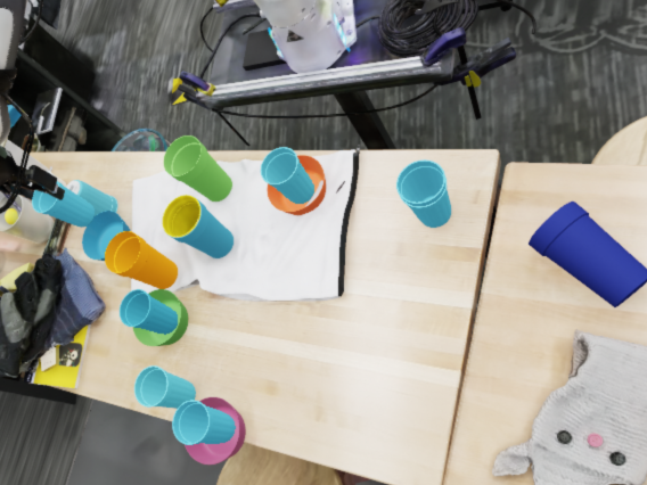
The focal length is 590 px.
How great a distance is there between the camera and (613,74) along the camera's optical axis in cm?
215.6

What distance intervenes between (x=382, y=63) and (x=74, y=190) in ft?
2.351

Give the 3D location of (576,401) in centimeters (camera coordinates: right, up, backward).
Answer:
(34.8, -22.9, -88.1)

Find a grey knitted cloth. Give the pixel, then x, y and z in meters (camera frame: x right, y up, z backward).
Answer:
[606, 425], at (0.382, -0.257, -0.867)

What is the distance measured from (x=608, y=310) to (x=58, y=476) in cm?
230.8

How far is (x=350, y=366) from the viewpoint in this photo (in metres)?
1.035

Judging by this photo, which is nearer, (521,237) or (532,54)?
(521,237)

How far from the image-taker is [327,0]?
128.0 centimetres

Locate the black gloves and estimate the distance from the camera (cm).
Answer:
(39, 302), 127.5 cm

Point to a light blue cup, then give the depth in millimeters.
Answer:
(276, 166), 1138 millimeters

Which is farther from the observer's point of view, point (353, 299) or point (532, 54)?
point (532, 54)

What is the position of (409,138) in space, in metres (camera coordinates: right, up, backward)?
(0.301, 0.384, -2.348)

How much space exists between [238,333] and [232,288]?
8.8cm

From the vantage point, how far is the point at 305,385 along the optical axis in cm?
104.9

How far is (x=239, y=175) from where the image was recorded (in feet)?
4.160

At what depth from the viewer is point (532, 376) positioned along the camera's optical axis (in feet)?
3.073

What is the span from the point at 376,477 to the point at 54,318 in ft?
2.630

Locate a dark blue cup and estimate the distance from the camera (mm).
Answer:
[596,252], 903 mm

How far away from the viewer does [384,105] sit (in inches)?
96.23

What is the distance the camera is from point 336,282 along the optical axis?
1085mm
